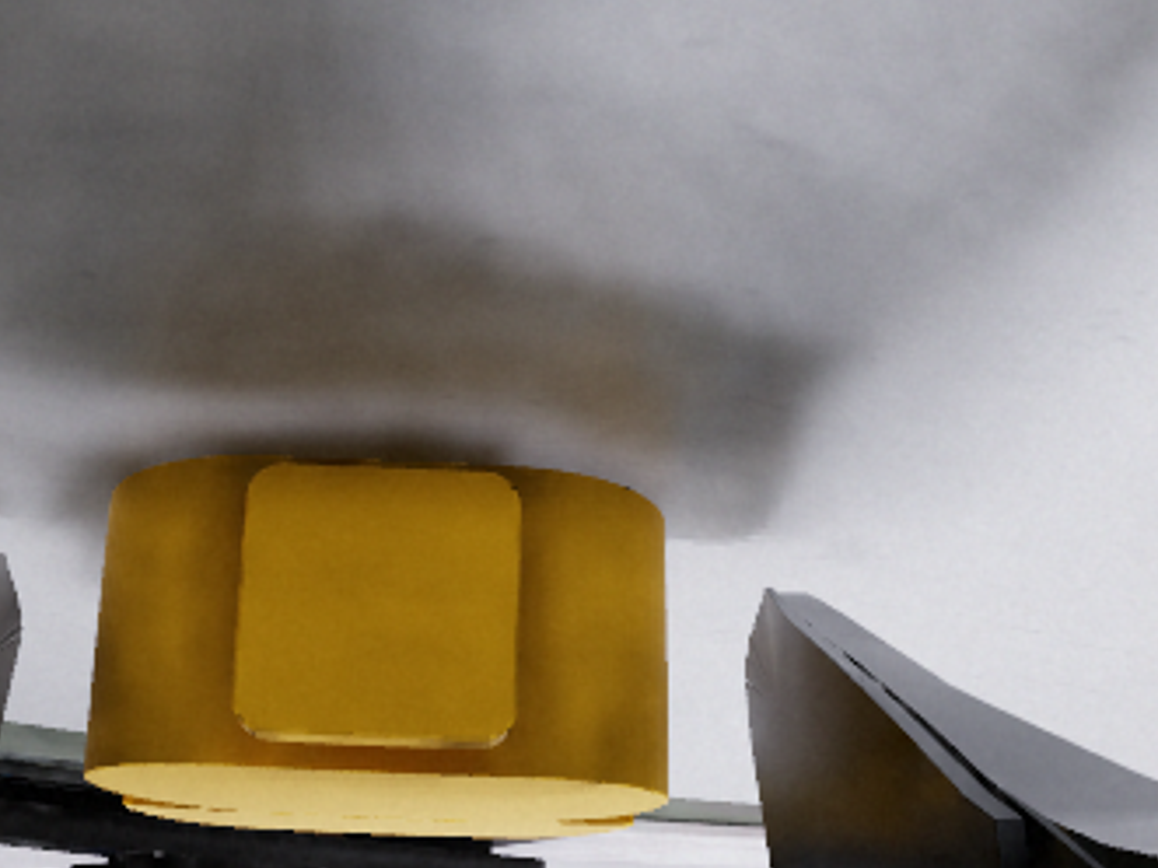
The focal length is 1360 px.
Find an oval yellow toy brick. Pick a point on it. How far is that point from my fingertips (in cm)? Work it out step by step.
Where the fingertips would meet: pixel (374, 569), depth ≈ 14.2 cm
Oval yellow toy brick: pixel (544, 691), depth ≈ 13.1 cm
Ahead = object depth - fingertip depth = 13.1 - 14.2 = -1.1 cm
Right of the fingertips ≈ 1.7 cm
Down from the fingertips ≈ 1.1 cm
Straight-line distance = sqrt(ahead^2 + right^2 + down^2) = sqrt((-1.1)^2 + 1.7^2 + 1.1^2) = 2.3 cm
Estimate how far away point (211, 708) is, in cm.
12.9
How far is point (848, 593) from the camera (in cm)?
18.2
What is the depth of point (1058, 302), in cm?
10.2
